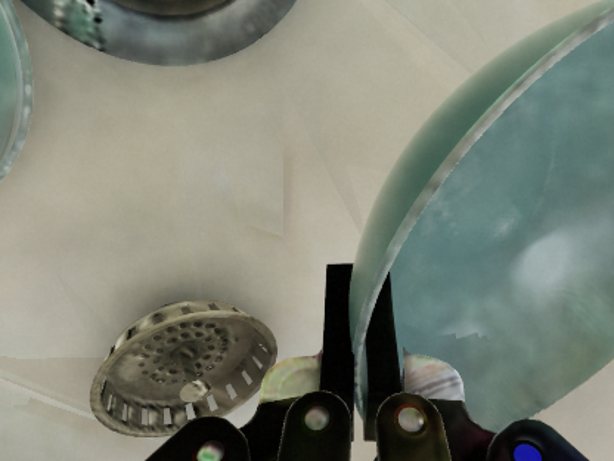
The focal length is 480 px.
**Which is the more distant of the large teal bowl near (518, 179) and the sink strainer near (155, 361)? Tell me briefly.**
Probably the sink strainer.

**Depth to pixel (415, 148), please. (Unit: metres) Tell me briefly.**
0.095 m from the camera.

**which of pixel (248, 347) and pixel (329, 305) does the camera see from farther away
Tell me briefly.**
It's pixel (248, 347).

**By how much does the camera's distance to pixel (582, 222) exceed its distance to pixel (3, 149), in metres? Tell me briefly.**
Estimated 0.030 m.

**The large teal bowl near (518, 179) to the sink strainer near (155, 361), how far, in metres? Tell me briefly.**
About 0.182 m, straight-line.

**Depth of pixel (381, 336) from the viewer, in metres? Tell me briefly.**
Looks like 0.100 m.

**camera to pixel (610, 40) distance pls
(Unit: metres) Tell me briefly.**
Around 0.118 m.

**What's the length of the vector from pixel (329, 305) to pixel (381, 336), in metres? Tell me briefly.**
The distance is about 0.015 m.

